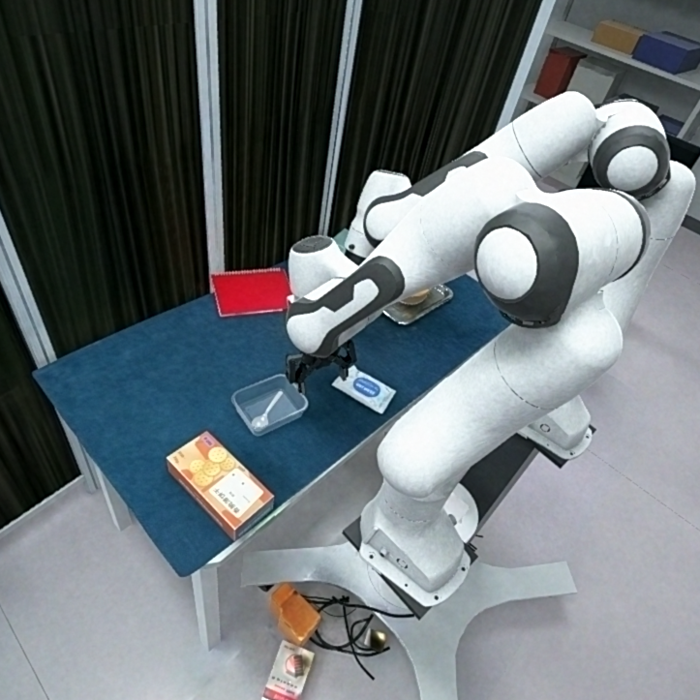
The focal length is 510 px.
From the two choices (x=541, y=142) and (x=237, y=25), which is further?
(x=237, y=25)

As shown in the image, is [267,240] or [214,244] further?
[267,240]

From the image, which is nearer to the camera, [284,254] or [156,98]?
[156,98]

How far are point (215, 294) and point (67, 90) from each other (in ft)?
1.861

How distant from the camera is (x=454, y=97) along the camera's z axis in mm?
1572

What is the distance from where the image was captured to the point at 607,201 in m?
0.508

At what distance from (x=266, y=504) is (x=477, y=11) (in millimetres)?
1398

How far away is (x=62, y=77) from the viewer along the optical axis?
943 mm

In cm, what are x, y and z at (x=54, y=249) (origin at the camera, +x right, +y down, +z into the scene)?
(-64.3, -21.9, 112.2)

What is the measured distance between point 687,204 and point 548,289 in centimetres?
57.0

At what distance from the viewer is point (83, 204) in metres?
1.114

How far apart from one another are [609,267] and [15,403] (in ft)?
4.371

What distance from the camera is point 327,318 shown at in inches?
29.10

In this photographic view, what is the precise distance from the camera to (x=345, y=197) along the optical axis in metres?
1.804

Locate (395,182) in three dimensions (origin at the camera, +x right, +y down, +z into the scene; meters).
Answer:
(0.091, -0.334, 1.026)

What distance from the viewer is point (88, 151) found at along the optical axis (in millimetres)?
1056

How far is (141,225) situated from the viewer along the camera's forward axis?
125.7cm

